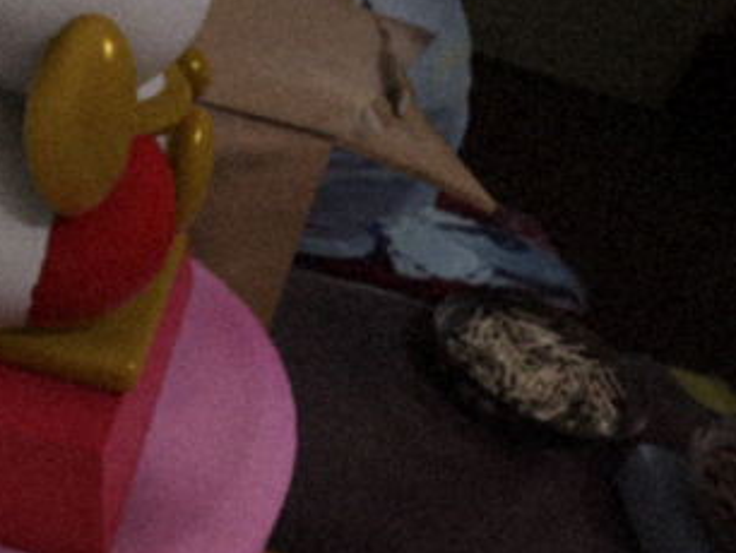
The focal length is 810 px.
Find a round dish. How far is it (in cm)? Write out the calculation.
Position in the image: (549, 433)
Endpoints: (434, 312), (636, 434)
Size in the image = sqrt((636 - 434)^2 + (434 - 312)^2) = 236 px
Actual size ≈ 14.0 cm
Distance from the camera = focal length * actual size / size in the image = 810 * 14.0 / 236 = 48.1 cm
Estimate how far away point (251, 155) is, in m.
0.26
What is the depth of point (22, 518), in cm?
10.8
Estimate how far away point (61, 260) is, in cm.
10.0
